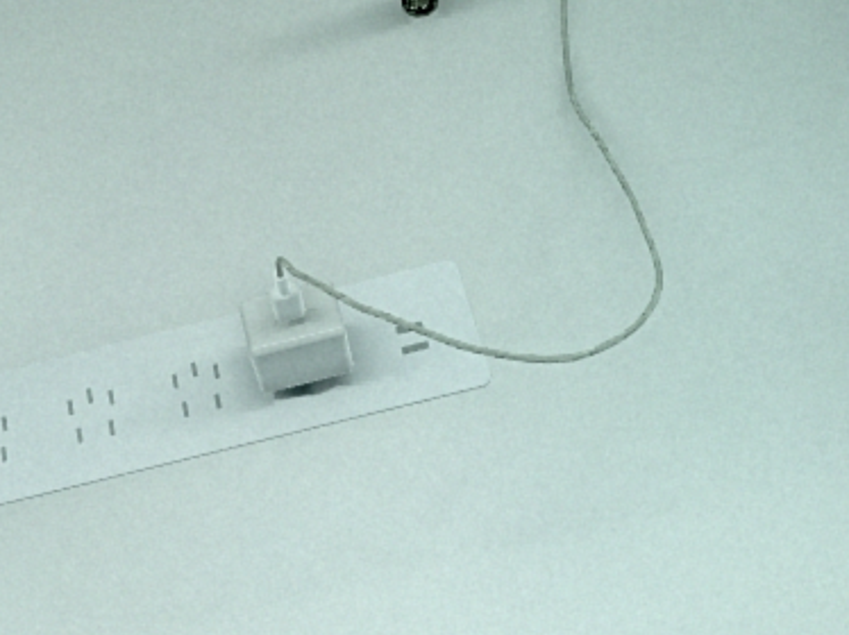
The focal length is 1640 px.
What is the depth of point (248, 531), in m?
0.600
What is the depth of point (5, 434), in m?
0.637
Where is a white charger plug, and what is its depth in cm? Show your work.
Location: (282, 336)
Edges: (245, 338), (340, 314)
Size in the image = √((340 - 245)² + (338 - 314)²) = 98 px
True size ≈ 3.5 cm
Depth = focal length × true size / size in the image = 1640 × 3.5 / 98 = 58.6 cm
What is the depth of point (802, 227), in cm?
61.9
